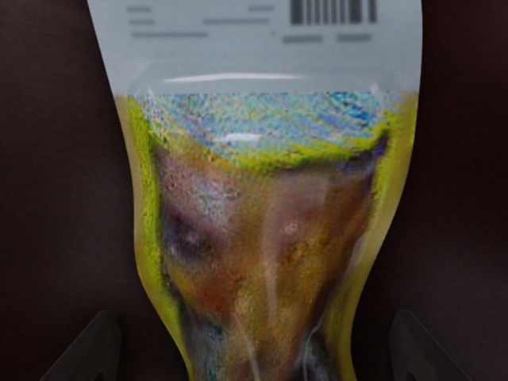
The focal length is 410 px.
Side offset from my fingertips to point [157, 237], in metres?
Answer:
0.026 meters to the left
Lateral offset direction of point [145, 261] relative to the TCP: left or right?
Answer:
Left
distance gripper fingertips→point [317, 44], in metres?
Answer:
0.077 meters
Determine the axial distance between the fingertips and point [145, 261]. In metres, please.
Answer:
0.008 meters
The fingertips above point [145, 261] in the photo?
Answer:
No
